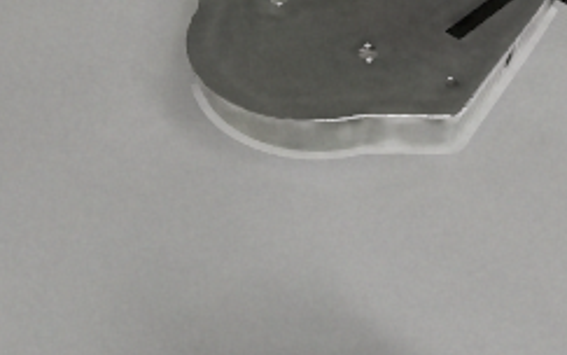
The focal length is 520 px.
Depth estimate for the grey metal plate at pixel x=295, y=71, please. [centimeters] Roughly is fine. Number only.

27

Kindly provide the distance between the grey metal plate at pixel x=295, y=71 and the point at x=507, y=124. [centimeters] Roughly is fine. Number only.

11

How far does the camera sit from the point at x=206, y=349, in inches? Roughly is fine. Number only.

8

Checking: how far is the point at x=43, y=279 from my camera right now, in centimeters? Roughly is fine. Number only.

24

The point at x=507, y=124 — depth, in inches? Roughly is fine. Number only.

10

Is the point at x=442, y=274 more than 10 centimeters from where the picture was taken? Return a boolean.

true

